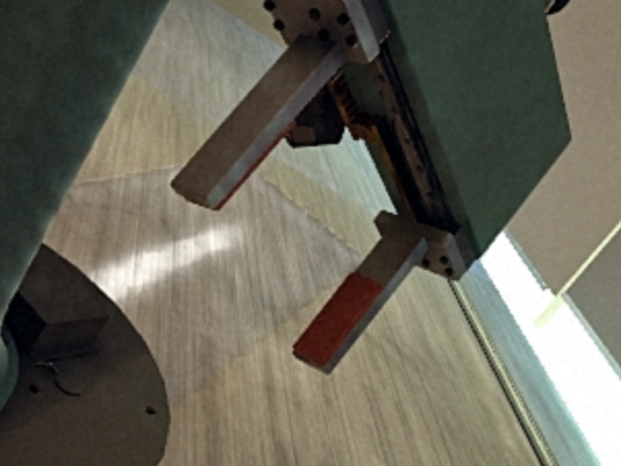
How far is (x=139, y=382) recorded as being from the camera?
35.24 inches

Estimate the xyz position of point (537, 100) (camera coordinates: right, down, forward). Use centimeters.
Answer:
(9.3, -5.4, 35.6)

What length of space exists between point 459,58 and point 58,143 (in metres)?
0.387

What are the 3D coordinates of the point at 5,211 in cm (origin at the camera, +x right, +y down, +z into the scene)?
(-21.4, -1.5, 63.0)

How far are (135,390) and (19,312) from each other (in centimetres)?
13.6

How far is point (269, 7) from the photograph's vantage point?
28.9 centimetres

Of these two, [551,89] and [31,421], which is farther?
[31,421]

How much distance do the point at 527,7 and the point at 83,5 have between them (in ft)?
1.094

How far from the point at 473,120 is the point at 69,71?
348 millimetres

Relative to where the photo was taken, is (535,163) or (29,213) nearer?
(535,163)

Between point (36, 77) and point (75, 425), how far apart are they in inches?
13.40

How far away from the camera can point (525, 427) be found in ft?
6.958

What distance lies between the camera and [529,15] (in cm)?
33.3

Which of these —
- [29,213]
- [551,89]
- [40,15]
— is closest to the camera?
[551,89]

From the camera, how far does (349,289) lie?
0.344 metres

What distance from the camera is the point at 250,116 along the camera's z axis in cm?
27.6

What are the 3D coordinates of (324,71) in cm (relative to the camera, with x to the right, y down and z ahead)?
(0.5, -5.1, 28.1)

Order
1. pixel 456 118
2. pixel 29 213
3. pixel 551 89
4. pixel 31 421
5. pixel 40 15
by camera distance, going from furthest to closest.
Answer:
1. pixel 31 421
2. pixel 29 213
3. pixel 40 15
4. pixel 551 89
5. pixel 456 118

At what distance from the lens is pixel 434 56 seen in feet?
0.981

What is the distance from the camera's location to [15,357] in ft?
2.625

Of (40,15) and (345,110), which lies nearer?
(345,110)

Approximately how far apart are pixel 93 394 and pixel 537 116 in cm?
59.8

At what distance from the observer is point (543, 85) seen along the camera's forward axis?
356 mm
